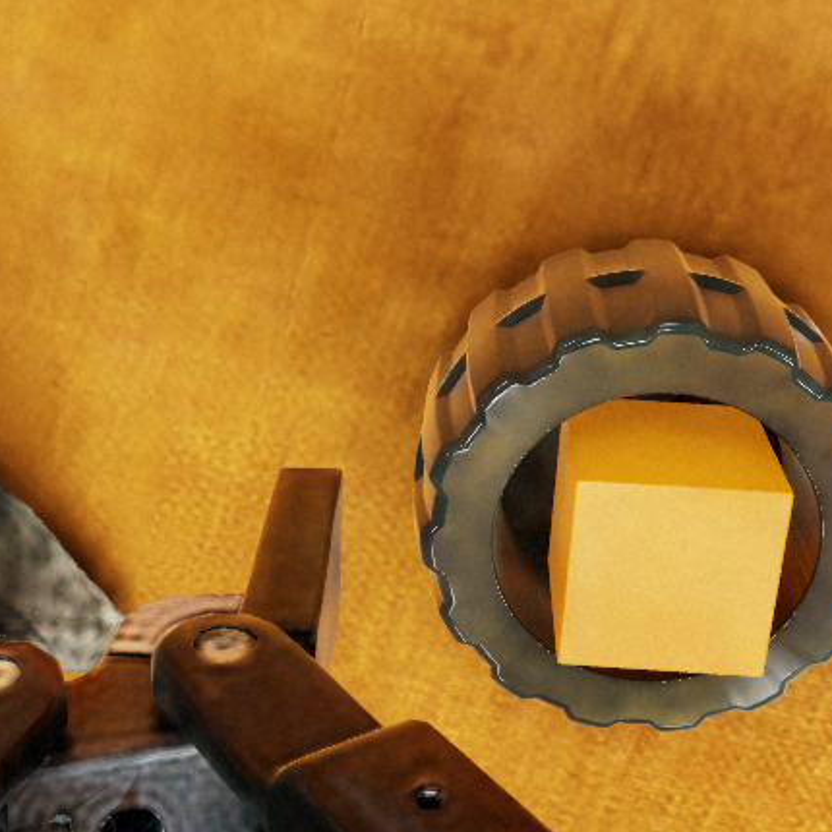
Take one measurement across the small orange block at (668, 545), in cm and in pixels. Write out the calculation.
True size ≈ 3.5 cm
Edge pixels: (661, 670), (678, 402)
Size in the image = √((678 − 661)² + (670 − 402)²) = 269 px
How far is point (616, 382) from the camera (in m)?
0.159
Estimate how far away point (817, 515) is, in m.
0.166
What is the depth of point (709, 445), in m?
0.166
